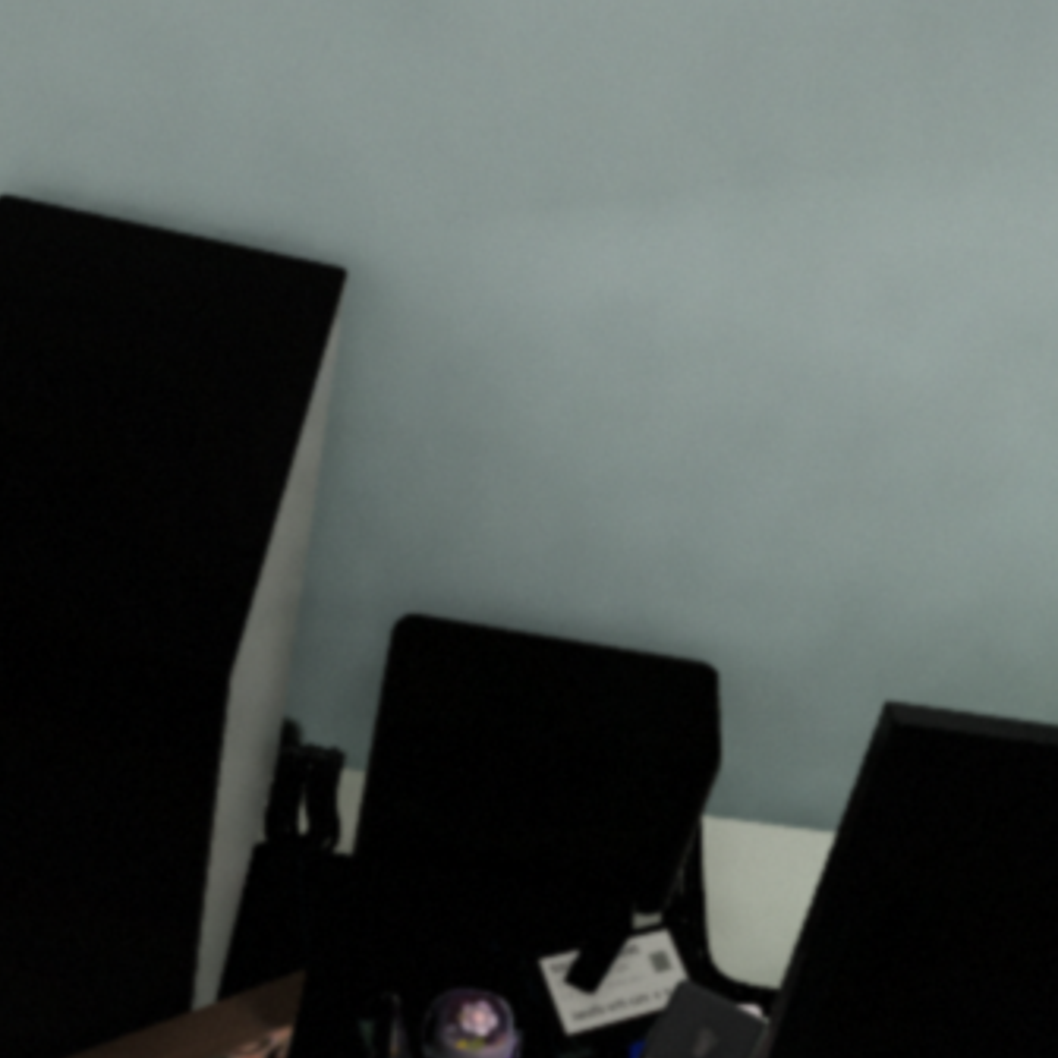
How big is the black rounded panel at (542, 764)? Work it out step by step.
Actual span ≈ 20.1 cm
Opposite edges: (371, 734), (711, 795)
Span in the image = √((711 - 371)² + (795 - 734)²) = 345 px
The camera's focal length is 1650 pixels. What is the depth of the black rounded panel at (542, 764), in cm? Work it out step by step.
Depth = focal length × actual span / span in the image = 1650 × 20.1 / 345 = 96.1 cm
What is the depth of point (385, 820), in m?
0.989
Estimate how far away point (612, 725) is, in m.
0.972
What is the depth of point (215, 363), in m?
0.765
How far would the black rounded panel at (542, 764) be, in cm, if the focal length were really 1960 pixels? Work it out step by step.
Depth = focal length × actual span / span in the image = 1960 × 20.1 / 345 = 114.2 cm
